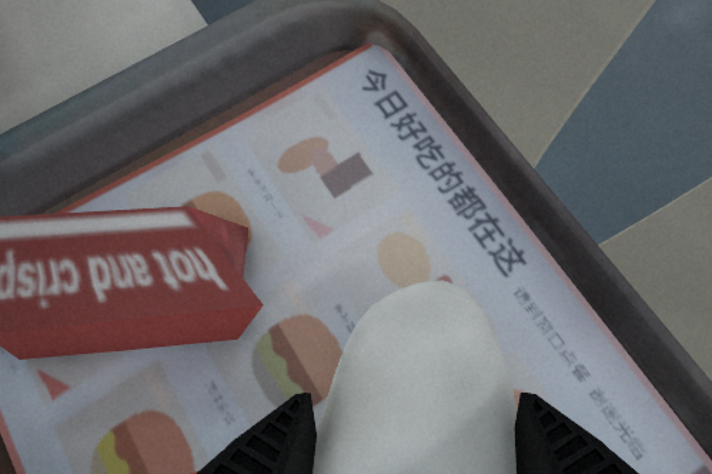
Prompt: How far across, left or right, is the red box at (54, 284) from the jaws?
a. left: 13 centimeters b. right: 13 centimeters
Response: a.

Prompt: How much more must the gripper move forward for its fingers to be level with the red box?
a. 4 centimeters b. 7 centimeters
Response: a.

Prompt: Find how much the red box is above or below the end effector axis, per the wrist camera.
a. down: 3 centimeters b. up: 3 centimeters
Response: b.

